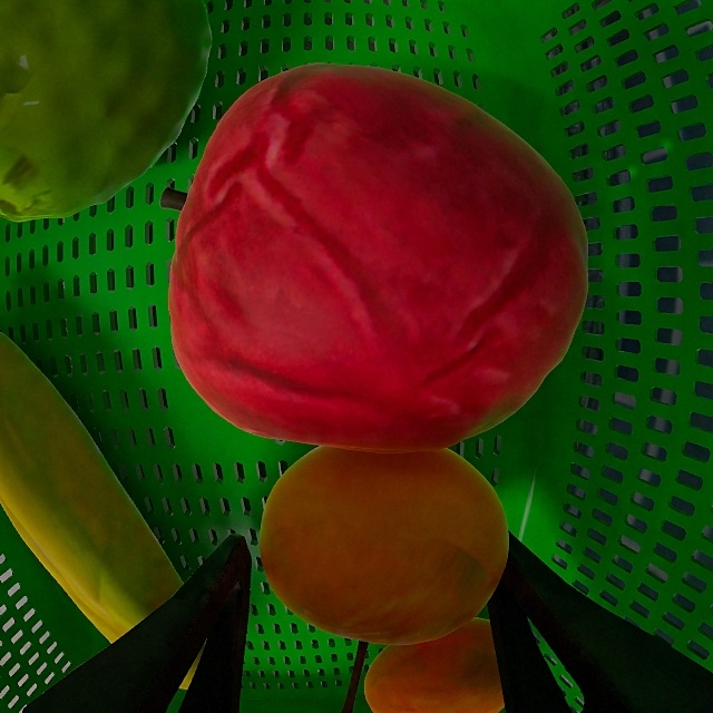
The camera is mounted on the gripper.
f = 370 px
wrist frame vert delta from the gripper's centerline to point (554, 120): Up by 11.7 centimetres
Vertical gripper aim correction toward point (651, 279) (wrist cam): Up
point (651, 279) offset from gripper (L/R): Right by 6.7 centimetres
gripper approach offset of point (208, 534): 0.8 centimetres
point (208, 534) lateral offset from the fingertips: Left by 5.0 centimetres
